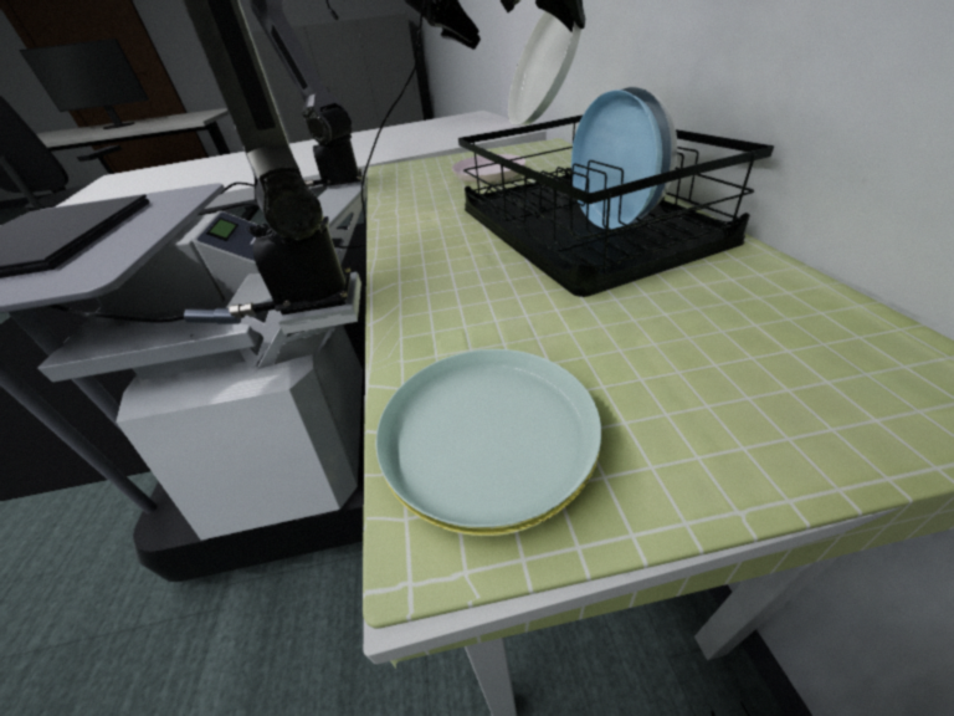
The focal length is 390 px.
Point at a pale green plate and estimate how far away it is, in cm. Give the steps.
Position in the image: (458, 424)
Endpoints: (376, 439), (600, 439)
Span in pixels = 600 − 376 = 224 px
Physical span ≈ 18.3 cm
Depth = focal length × physical span ÷ span in pixels = 390 × 18.3 ÷ 224 = 31.9 cm
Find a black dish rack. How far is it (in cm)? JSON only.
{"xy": [567, 189], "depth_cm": 46.7}
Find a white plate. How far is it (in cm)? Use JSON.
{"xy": [553, 60], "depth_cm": 61.6}
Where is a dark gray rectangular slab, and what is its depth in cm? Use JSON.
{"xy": [51, 229], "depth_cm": 69.2}
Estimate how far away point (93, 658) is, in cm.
90.9
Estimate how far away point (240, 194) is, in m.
1.11
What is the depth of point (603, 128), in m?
0.59
